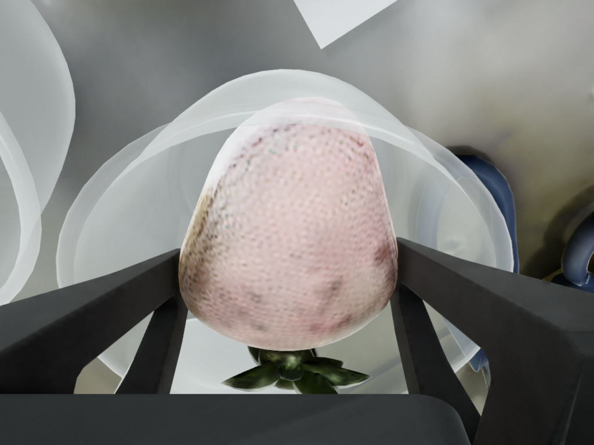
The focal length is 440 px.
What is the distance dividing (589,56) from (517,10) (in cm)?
2.7

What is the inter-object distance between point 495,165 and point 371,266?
2.88 inches

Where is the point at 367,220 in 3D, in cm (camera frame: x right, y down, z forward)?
(1.5, 0.0, 9.4)

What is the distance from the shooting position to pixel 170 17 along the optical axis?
0.383 feet

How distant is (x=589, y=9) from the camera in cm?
11.7

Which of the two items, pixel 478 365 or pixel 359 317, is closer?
pixel 359 317

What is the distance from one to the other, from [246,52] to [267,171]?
52mm

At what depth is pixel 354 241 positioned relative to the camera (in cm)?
9.3

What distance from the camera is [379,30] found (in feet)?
0.392

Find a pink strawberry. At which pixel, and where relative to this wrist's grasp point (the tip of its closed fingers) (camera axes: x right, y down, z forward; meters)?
(292,199), offset (0.001, -0.016, -0.038)

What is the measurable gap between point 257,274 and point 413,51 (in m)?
0.078

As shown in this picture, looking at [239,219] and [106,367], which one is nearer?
[239,219]

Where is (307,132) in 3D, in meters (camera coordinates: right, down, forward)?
(0.002, -0.018, 0.087)

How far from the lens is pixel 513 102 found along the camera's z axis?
0.435ft

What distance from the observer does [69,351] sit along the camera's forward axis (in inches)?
2.52

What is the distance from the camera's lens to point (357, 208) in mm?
91

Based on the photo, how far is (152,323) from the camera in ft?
0.363

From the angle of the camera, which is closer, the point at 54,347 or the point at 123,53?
the point at 54,347
